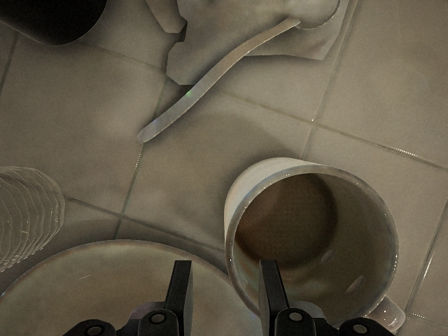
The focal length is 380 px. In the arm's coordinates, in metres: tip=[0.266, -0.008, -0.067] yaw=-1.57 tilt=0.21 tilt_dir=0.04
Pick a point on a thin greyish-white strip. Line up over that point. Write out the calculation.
Thin greyish-white strip: at (154, 129)
Where the gripper would land: (226, 266)
Gap right in the image ≈ -0.051 m
Gap up in the image ≈ 0.068 m
Image right, in the arm's axes = (cos(yaw), sin(yaw)) = (cos(-1.57), sin(-1.57)) = (0.001, -1.000)
Image up, in the arm's axes = (-sin(yaw), cos(yaw)) = (1.000, 0.001)
Move = gap right * image right + gap up * image up = -0.051 * (0.001, -1.000) + 0.068 * (1.000, 0.001) = (0.068, 0.051) m
Goal = tip + move = (0.266, -0.008) + (0.068, 0.051) = (0.334, 0.043) m
Distance to move = sqrt(0.068^2 + 0.051^2) = 0.085 m
Lined up to begin with (within 0.02 m)? 0.085 >= 0.02, so no
